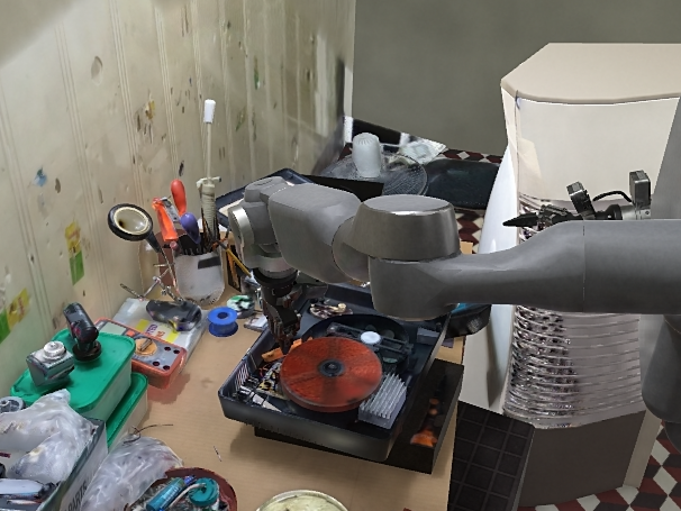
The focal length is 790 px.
I want to know how far the point at (466, 496) is from the camera. Use m. -> ~1.48m
The magnifier stand at (129, 226) — depth? Use m. -> ~1.34m
Depth comparison between the point at (535, 447) and the point at (67, 505): which is farther? -> The point at (535, 447)
I'd like the distance from the camera to the point at (124, 229). Use m. -> ~1.33m
Of the two, the point at (289, 401) and the point at (260, 217), which one is farther back? -> The point at (289, 401)
Depth of the point at (273, 254) from the viewer? Use m. -> ~1.11m
Based on this photo, what's the distance between the point at (67, 505) and the point at (273, 254)? Use m. -> ~0.43m
